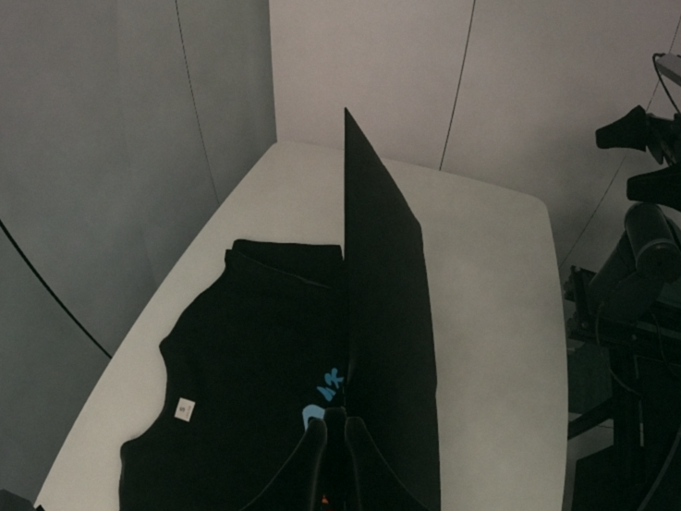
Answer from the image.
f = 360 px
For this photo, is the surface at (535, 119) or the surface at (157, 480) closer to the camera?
the surface at (157, 480)
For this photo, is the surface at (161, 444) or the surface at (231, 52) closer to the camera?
the surface at (161, 444)
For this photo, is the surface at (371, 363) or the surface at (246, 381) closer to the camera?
the surface at (371, 363)
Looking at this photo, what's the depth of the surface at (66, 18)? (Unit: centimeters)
26 centimeters
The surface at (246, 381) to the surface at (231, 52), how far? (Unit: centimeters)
60 centimeters
